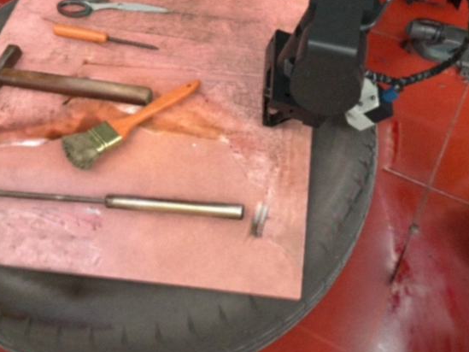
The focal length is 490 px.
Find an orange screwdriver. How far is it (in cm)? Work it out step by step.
Pixel: (78, 32)
Endpoints: (52, 28), (155, 46)
Span in the image = sqrt((155 - 52)^2 + (46 - 28)^2) = 105 px
True span: about 14.2 cm
Depth = focal length * true span / span in the image = 490 * 14.2 / 105 = 66.3 cm
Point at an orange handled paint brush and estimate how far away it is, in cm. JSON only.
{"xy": [90, 140], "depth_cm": 55.3}
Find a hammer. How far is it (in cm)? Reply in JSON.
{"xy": [55, 84], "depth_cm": 59.9}
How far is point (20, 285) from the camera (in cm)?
48.9
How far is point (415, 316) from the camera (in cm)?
68.8
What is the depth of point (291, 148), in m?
0.569
